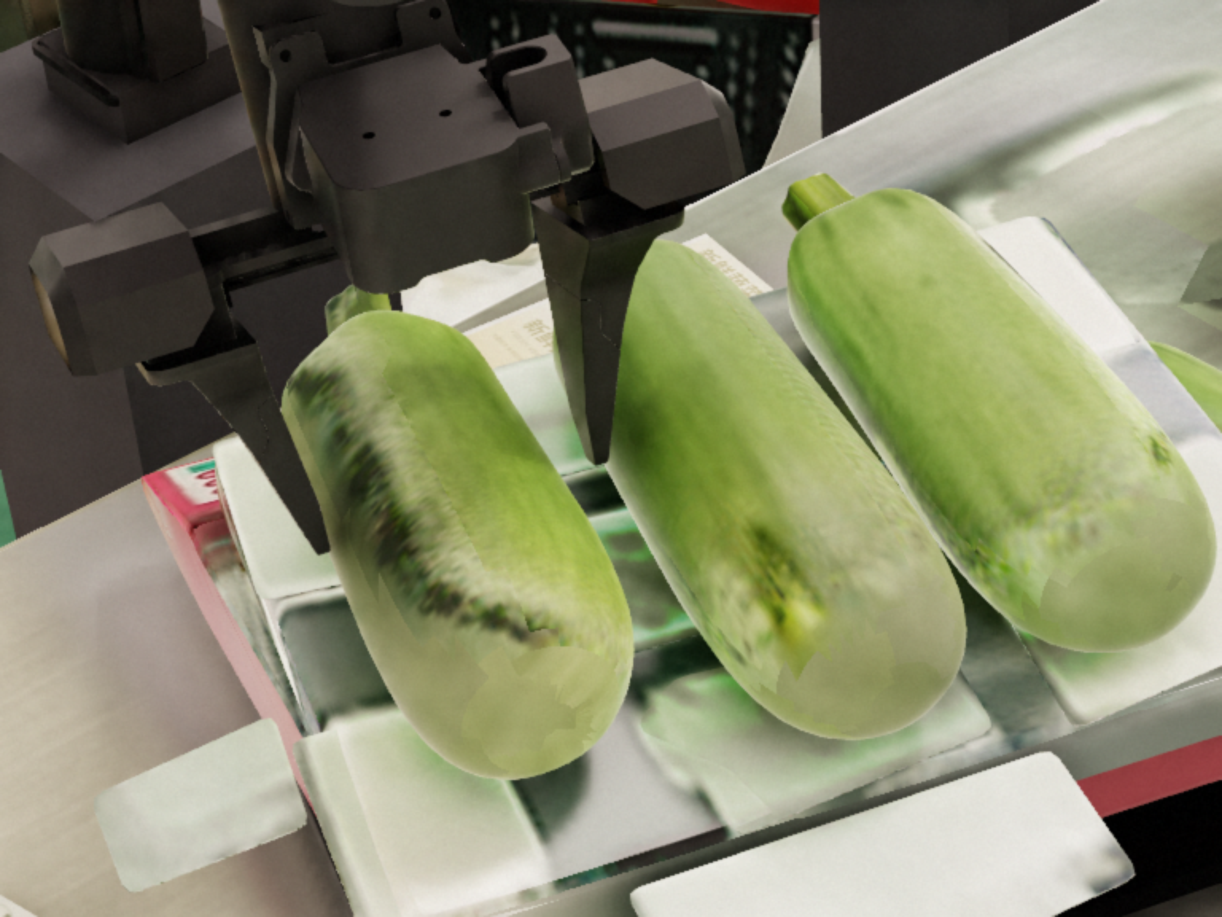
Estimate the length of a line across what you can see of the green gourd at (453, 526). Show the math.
True span ≈ 6.6 cm
Opposite edges: (342, 586), (558, 471)
Apparent span = √((558 − 342)² + (586 − 471)²) = 245 px
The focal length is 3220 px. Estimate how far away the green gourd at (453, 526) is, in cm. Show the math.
Depth = focal length × true span / apparent span = 3220 × 6.6 / 245 = 86.7 cm
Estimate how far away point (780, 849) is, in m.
0.840
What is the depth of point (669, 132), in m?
0.849
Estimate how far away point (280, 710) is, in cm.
93.8
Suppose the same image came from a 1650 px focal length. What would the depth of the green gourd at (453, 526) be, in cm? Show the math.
Depth = focal length × true span / apparent span = 1650 × 6.6 / 245 = 44.4 cm
